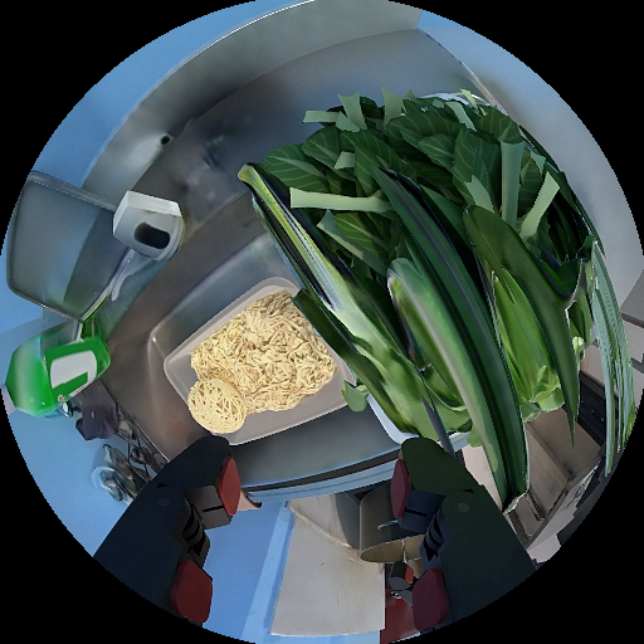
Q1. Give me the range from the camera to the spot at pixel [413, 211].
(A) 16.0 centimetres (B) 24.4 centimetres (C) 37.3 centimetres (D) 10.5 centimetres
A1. D

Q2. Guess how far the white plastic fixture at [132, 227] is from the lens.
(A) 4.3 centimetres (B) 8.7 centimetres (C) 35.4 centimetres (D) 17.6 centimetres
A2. D

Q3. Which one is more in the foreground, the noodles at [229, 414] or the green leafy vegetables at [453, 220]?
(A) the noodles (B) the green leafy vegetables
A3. B

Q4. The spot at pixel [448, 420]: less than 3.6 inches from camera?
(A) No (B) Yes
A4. A

